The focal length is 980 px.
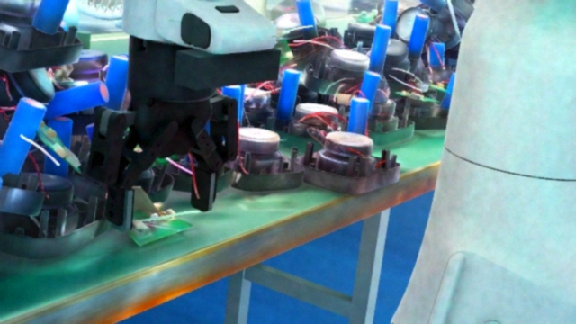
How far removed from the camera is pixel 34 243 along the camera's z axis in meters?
0.770

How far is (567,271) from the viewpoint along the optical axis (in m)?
0.616

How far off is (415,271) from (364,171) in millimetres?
360

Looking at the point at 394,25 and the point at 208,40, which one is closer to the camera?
the point at 208,40

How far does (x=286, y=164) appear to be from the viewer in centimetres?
105.4

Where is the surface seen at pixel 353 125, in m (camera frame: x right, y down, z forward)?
(0.074, -0.041, 1.113)

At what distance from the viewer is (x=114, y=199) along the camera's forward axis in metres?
0.806

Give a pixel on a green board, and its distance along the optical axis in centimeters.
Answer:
[152, 225], 85.0 centimeters

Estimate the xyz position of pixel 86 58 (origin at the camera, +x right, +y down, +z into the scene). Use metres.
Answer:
(-0.197, -0.102, 0.965)

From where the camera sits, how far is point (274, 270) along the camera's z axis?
228.9 cm

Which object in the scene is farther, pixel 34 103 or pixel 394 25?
pixel 394 25

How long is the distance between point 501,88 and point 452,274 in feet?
0.406

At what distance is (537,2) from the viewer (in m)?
0.637

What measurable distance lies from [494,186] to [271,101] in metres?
0.721

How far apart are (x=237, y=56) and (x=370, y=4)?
1.942 meters

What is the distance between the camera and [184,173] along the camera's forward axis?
97.8 centimetres

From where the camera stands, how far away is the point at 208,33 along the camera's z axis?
0.736 metres

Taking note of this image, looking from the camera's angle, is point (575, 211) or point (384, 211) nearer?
point (575, 211)
